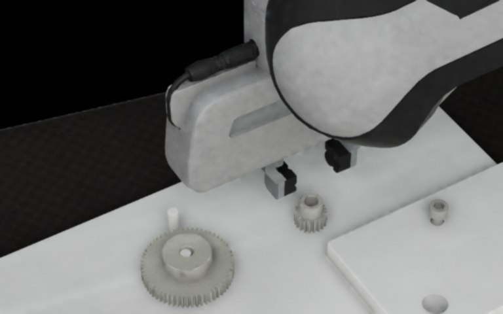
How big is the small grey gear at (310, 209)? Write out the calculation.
Real size ≈ 2.7 cm
Endpoints: (310, 193), (310, 232)
Size in the image = 232 − 193 = 39 px
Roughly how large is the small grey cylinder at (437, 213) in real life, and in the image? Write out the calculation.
Real size ≈ 1.9 cm
Endpoints: (436, 225), (439, 198)
Size in the image = √((439 − 436)² + (225 − 198)²) = 27 px
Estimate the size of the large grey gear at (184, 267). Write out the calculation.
Real size ≈ 6.2 cm
Endpoints: (140, 267), (234, 267)
Size in the image = 234 − 140 = 94 px
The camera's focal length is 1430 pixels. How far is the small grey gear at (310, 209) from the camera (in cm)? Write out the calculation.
Depth = focal length × real size ÷ size in the image = 1430 × 2.7 ÷ 39 = 99.0 cm
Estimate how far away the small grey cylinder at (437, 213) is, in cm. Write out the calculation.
Depth = focal length × real size ÷ size in the image = 1430 × 1.9 ÷ 27 = 100.6 cm
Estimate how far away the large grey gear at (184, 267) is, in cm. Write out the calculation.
Depth = focal length × real size ÷ size in the image = 1430 × 6.2 ÷ 94 = 94.3 cm
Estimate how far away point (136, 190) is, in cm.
102.3
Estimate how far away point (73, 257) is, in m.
0.97
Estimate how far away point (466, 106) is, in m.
1.08
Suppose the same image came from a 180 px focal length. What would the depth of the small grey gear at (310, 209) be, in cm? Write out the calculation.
Depth = focal length × real size ÷ size in the image = 180 × 2.7 ÷ 39 = 12.5 cm
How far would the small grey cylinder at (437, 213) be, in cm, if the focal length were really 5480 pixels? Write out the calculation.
Depth = focal length × real size ÷ size in the image = 5480 × 1.9 ÷ 27 = 385.6 cm
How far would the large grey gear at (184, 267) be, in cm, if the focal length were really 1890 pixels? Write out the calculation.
Depth = focal length × real size ÷ size in the image = 1890 × 6.2 ÷ 94 = 124.7 cm
